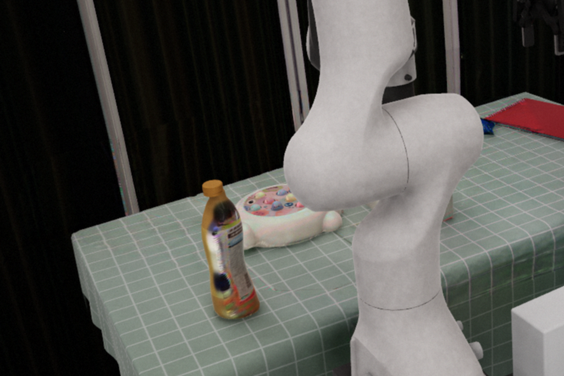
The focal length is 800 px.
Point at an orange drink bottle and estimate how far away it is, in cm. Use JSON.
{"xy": [231, 277], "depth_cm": 125.1}
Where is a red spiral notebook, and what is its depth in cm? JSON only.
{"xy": [559, 118], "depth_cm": 192.6}
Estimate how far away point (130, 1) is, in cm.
175.5
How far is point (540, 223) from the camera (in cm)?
146.7
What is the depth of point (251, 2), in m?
1.872
